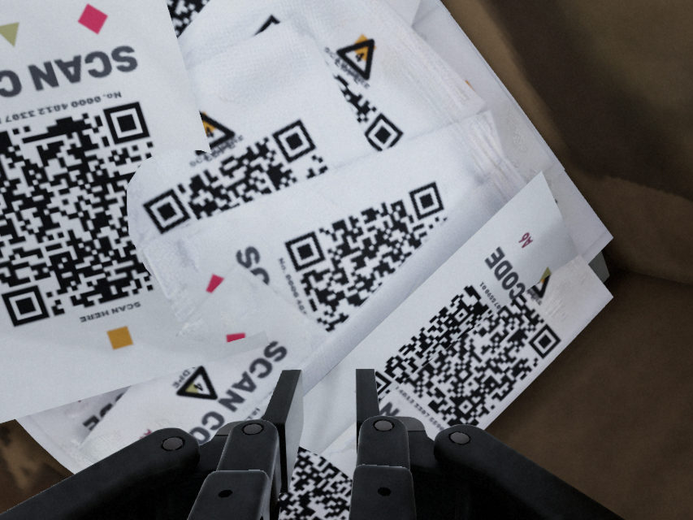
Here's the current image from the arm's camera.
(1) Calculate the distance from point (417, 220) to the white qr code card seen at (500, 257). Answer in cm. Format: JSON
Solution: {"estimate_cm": 3.8}
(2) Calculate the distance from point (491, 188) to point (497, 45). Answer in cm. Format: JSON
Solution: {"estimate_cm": 5.7}
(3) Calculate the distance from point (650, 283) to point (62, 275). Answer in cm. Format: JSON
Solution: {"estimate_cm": 25.8}
